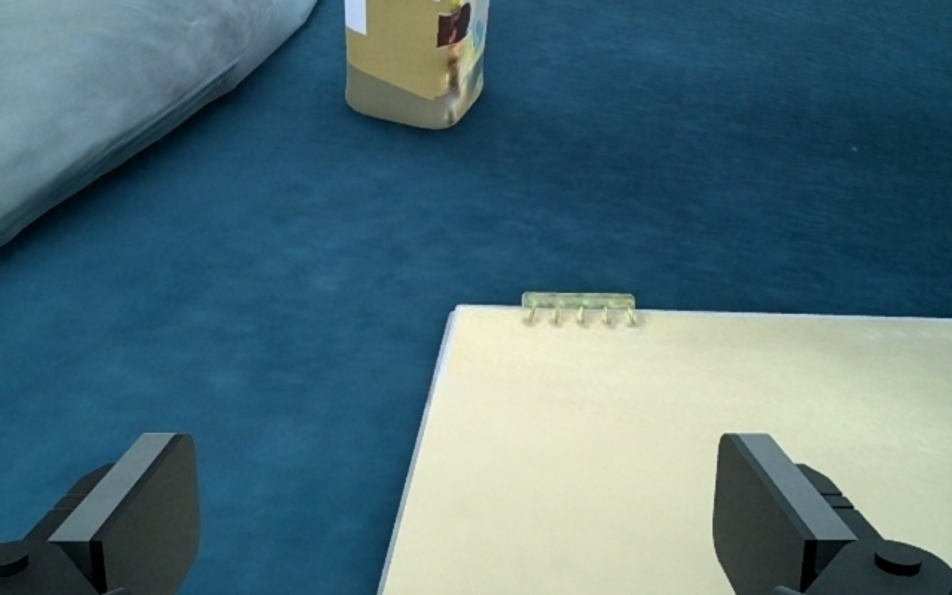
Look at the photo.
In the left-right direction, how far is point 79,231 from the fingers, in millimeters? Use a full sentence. The lateral shift required before the jaws line up with point 79,231 is 149 millimeters left.
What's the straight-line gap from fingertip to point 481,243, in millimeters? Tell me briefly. Straight-line range from the fingertips to point 481,243: 209 millimeters.
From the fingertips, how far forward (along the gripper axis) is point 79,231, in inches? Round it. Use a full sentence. Along the tool axis, point 79,231 sits beyond the tool tip by 8 inches.
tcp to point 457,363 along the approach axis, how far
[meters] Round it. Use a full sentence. The forward distance from the fingertips along the tool axis to point 457,363 is 0.14 meters.
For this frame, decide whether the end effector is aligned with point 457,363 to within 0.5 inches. no
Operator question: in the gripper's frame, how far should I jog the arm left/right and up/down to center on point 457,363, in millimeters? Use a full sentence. The alignment correction needed for point 457,363 in the tool frame is 1 millimeter left and 25 millimeters down.
